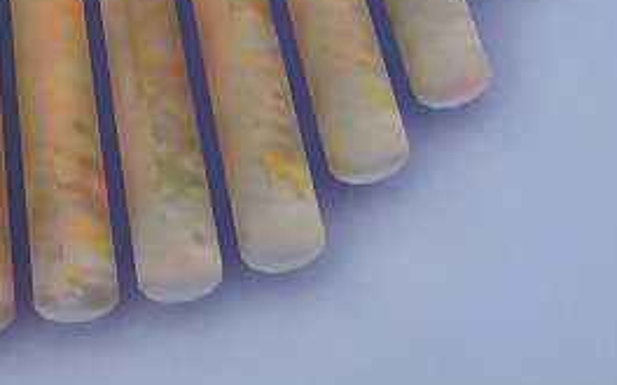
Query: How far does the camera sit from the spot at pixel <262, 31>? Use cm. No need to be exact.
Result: Maybe 18 centimetres.
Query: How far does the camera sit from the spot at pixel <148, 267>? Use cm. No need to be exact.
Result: I'd say 16 centimetres.
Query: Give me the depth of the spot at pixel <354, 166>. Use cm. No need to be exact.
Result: Somewhere near 17 centimetres.
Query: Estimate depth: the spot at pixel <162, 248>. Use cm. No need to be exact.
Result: Maybe 16 centimetres.
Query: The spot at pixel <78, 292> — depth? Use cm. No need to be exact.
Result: The camera is 17 centimetres from the spot at pixel <78, 292>.
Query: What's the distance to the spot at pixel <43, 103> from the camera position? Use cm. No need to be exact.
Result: 18 centimetres from the camera.
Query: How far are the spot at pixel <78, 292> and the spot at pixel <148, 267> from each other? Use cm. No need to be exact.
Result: Roughly 1 centimetre in a straight line.
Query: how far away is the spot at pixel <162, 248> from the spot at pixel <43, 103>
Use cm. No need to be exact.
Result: Around 3 centimetres.
